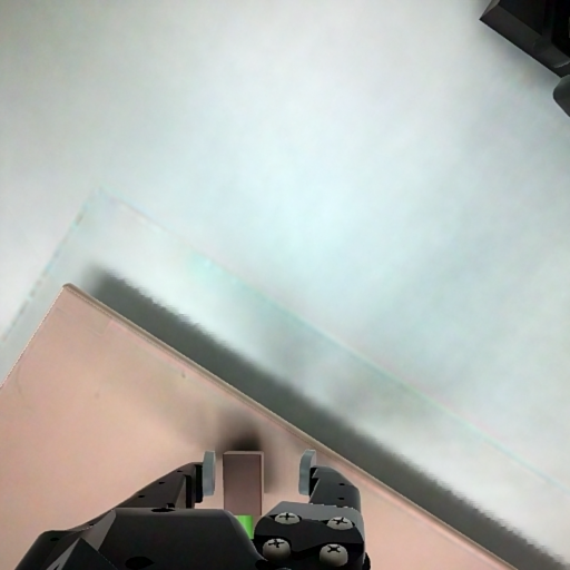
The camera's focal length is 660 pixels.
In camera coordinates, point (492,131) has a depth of 213 mm.
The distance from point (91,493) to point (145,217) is 90 mm.
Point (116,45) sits 208 mm from the camera.
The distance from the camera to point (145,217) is 215 mm.
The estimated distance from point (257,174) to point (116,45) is 60 mm.
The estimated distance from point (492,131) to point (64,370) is 156 mm.
